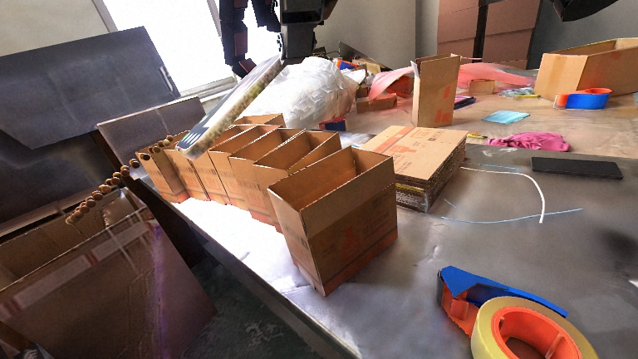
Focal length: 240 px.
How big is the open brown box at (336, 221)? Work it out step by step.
Real size ≈ 23.7 cm
Opposite edges: (287, 246), (396, 192)
Apparent size = √((396 − 287)² + (246 − 192)²) = 122 px
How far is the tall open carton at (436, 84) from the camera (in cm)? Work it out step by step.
Real size ≈ 32.3 cm
Opposite edges: (436, 54), (438, 126)
Apparent size = √((438 − 436)² + (126 − 54)²) = 72 px
Depth = focal length × real size / apparent size = 240 × 32.3 / 72 = 107.7 cm
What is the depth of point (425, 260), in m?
0.471
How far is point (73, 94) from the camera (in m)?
1.089
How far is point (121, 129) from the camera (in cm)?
111.2
